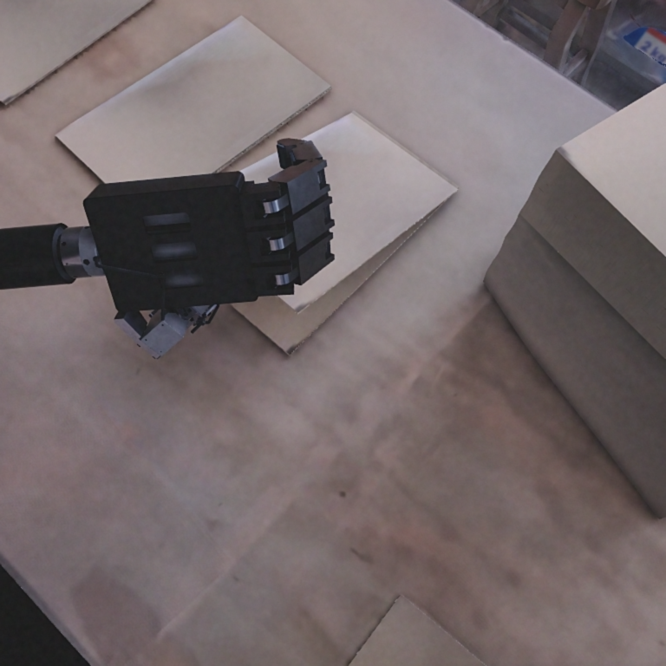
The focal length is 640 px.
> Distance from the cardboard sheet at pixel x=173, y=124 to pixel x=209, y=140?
5.2 cm
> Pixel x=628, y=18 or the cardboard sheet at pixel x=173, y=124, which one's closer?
the cardboard sheet at pixel x=173, y=124
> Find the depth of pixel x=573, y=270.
59.2 cm
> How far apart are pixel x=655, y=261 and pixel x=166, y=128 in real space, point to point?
59.3 cm
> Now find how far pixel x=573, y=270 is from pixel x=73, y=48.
69.9 cm
